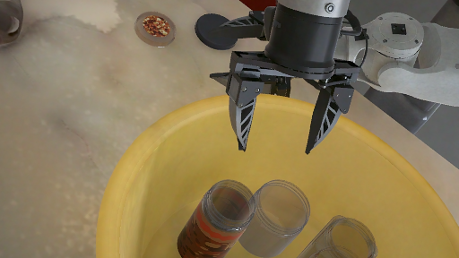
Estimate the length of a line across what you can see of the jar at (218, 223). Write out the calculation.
True size: about 6.3 cm
Opposite edges: (195, 209), (239, 237)
Size in pixels = sqrt((239 - 195)^2 + (237 - 209)^2) = 52 px
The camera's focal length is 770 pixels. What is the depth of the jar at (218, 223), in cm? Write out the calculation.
Depth = focal length * true size / size in pixels = 770 * 6.3 / 52 = 93.3 cm
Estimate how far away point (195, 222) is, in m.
0.929
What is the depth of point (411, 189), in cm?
101.6
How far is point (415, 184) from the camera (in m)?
1.013
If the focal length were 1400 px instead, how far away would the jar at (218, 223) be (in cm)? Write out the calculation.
Depth = focal length * true size / size in pixels = 1400 * 6.3 / 52 = 169.6 cm
